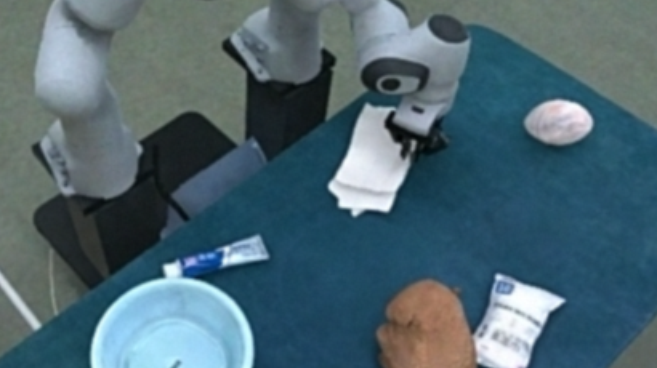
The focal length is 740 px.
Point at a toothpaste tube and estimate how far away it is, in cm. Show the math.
Pixel: (253, 252)
Endpoints: (176, 267), (264, 246)
Size in pixels = √((264 − 176)² + (267 − 246)²) = 90 px
Real size ≈ 17.4 cm
Distance from the camera = focal length × real size / size in pixels = 740 × 17.4 / 90 = 143.1 cm
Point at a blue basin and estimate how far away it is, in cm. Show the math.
Pixel: (153, 333)
Endpoints: (91, 354), (252, 354)
Size in pixels = 252 − 91 = 161 px
Real size ≈ 25.9 cm
Distance from the camera = focal length × real size / size in pixels = 740 × 25.9 / 161 = 119.0 cm
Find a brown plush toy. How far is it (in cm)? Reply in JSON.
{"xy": [425, 360], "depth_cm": 116.0}
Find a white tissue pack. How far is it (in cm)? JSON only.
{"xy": [519, 319], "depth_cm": 128.8}
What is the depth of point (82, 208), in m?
1.444
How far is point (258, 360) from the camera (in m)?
1.284
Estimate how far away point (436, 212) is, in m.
1.464
